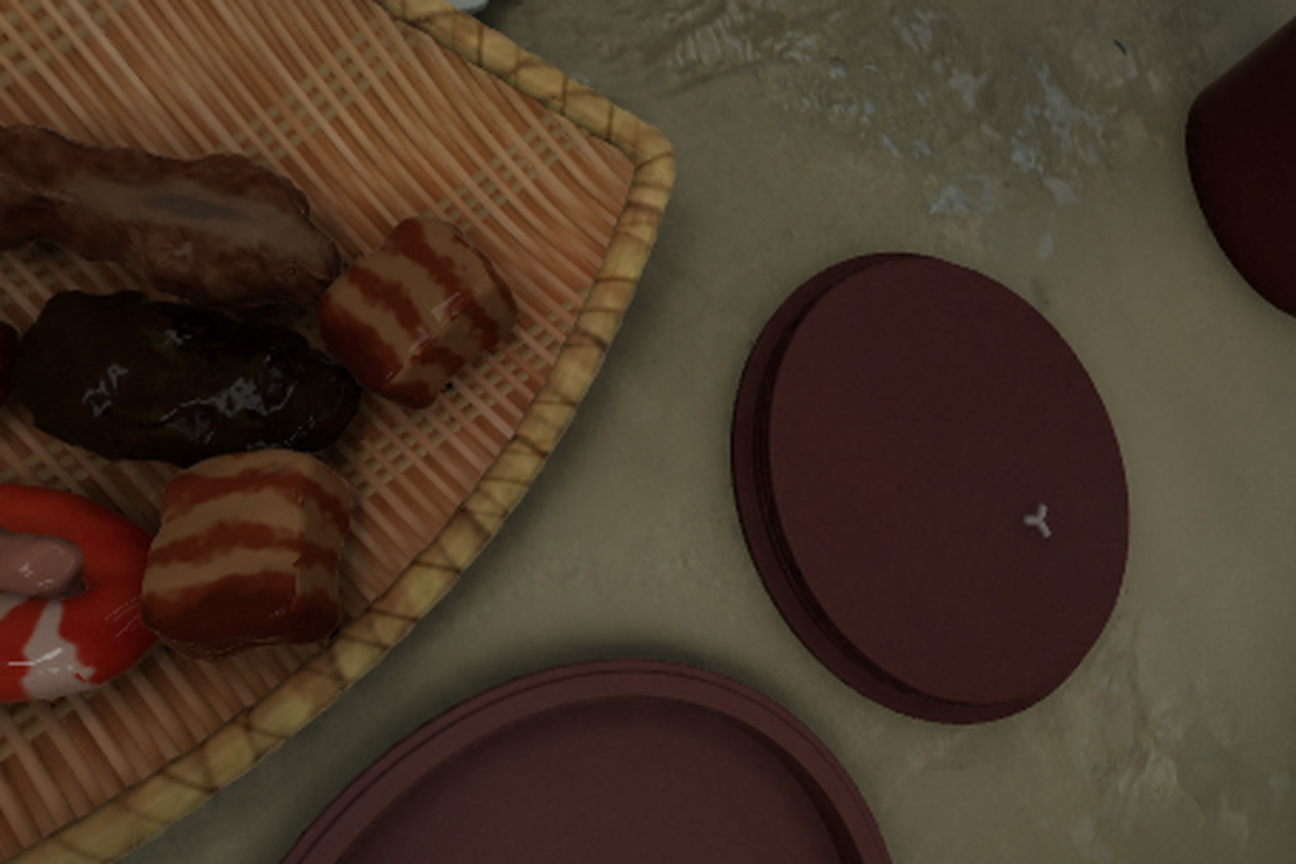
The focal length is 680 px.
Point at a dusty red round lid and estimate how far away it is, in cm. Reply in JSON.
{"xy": [891, 524], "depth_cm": 18.4}
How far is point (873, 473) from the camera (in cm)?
18.6
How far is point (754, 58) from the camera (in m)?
0.219
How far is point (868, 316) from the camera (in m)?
0.197
